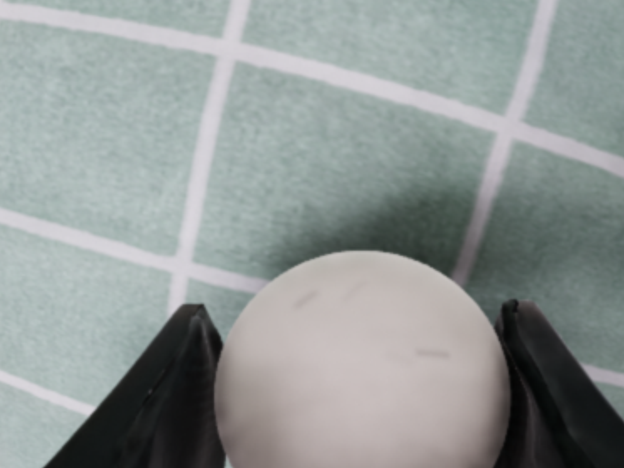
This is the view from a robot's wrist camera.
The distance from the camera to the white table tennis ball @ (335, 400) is 2.4 inches.
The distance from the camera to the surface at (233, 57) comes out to 3.8 inches.
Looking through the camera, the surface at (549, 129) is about 3.6 inches away.
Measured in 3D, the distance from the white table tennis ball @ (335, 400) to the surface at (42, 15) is 3.4 inches.
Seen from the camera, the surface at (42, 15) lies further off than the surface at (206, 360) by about 0.8 inches.
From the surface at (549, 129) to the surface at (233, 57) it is 2.1 inches.
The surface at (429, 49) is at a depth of 3.6 inches.
